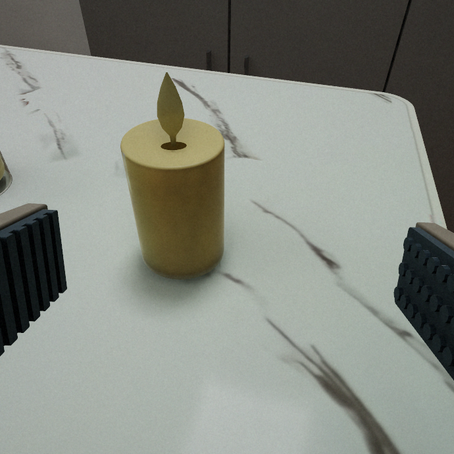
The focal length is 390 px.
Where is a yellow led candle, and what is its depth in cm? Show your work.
Pixel: (154, 152)
Edges: (160, 86), (198, 276)
Span in pixels = sqrt((198 - 160)^2 + (276 - 86)^2) = 194 px
Real span: about 9.9 cm
Depth = focal length * real span / span in pixels = 390 * 9.9 / 194 = 19.9 cm
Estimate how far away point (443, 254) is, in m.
0.07
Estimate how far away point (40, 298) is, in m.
0.08
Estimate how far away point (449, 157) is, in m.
1.04
